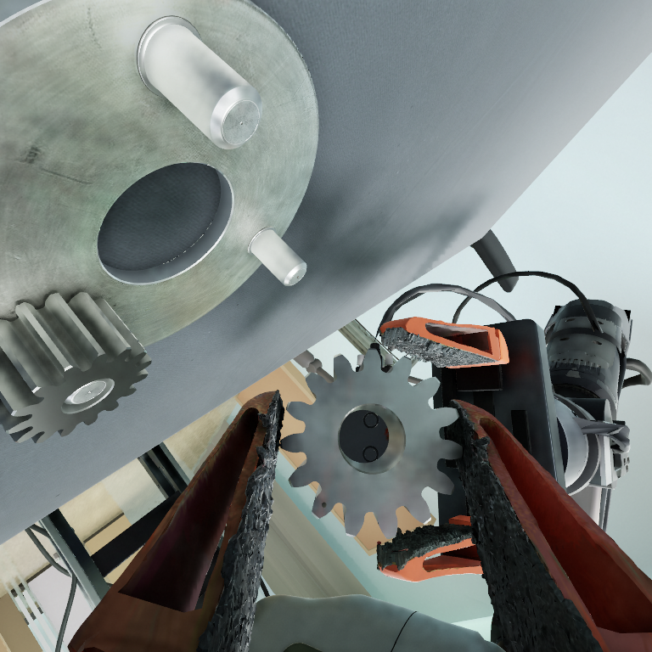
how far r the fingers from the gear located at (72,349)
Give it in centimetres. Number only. 8.6
